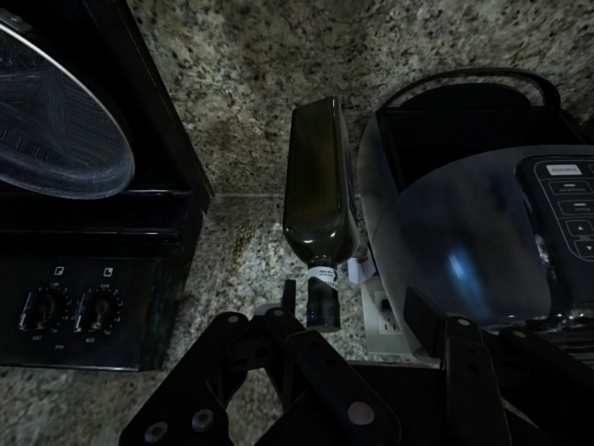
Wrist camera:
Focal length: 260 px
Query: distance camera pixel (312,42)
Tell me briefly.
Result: About 321 mm.
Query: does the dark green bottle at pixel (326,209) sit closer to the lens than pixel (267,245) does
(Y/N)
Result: Y.
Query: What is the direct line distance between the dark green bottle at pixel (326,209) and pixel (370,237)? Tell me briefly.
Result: Roughly 149 mm.
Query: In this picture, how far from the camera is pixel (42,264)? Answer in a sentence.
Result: The camera is 379 mm from pixel (42,264).
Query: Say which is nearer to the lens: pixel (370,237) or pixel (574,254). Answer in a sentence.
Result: Pixel (574,254) sits closer.
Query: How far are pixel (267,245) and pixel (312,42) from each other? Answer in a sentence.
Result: That's roughly 327 mm.
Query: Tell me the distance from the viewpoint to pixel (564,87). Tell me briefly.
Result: Approximately 353 mm.
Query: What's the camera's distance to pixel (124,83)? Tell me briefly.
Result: 311 mm from the camera.
